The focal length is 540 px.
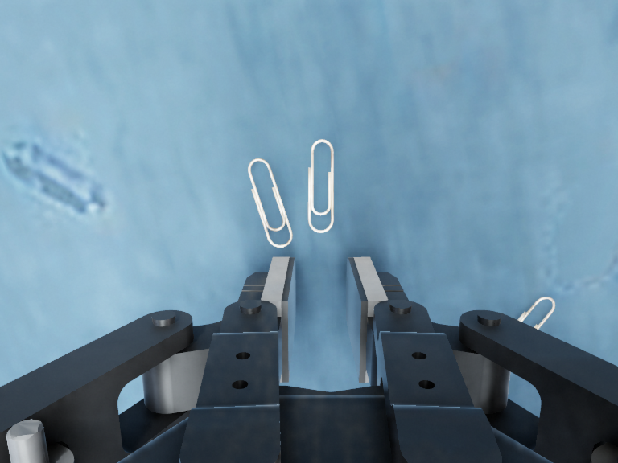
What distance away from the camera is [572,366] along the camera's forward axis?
0.098m

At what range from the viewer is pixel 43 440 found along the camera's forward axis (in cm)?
8.1

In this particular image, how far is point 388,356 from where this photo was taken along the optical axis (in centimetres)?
9.1

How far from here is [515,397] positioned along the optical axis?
0.179m

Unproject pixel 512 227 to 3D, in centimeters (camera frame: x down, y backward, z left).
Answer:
(-0.1, -16.3, -6.2)

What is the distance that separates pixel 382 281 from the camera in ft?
0.499

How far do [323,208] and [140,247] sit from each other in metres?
0.057

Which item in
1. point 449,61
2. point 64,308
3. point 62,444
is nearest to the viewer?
point 62,444

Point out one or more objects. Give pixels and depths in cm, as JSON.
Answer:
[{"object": "silver paper clip", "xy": [331, 195], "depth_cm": 15.9}]

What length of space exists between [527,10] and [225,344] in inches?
4.76

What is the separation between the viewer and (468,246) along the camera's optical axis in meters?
0.165

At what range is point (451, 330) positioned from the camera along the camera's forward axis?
4.82 inches

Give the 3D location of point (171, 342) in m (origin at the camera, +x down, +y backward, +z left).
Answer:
(0.023, -0.110, 0.028)

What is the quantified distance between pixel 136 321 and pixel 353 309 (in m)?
0.058

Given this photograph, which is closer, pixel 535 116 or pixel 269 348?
pixel 269 348

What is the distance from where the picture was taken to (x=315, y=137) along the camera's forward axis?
0.511 ft

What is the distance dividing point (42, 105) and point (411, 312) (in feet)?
0.386
